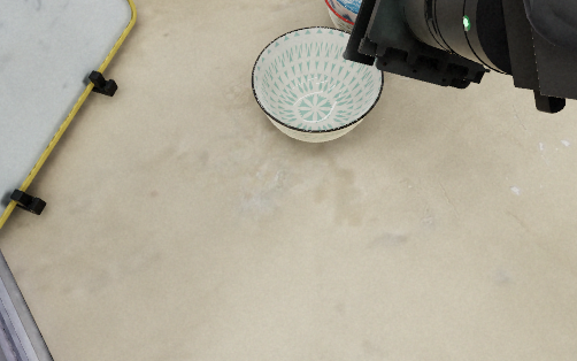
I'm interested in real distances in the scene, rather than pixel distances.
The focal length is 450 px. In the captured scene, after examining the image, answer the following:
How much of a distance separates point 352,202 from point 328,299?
0.092m

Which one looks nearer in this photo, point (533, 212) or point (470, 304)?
point (470, 304)

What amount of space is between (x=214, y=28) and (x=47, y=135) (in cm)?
21.9

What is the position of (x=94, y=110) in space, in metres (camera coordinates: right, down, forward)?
(-0.208, -0.074, 0.469)

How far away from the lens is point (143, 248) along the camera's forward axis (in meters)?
0.399

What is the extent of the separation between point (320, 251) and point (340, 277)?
0.029 m

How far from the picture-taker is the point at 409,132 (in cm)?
44.9

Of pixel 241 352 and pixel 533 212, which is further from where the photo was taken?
pixel 533 212

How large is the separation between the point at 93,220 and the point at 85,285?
2.47 inches

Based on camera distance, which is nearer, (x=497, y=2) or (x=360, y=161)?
(x=497, y=2)

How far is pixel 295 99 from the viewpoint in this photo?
1.493 feet

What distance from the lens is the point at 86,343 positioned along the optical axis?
36.3 cm

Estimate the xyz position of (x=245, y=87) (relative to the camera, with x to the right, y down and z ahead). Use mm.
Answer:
(-47, -98, 478)

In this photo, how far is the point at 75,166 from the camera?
439 millimetres

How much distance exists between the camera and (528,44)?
15.2cm

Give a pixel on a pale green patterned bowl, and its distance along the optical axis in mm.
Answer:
(323,91), 458 mm

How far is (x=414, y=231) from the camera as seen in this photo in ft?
1.326

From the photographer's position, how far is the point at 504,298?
1.240 ft
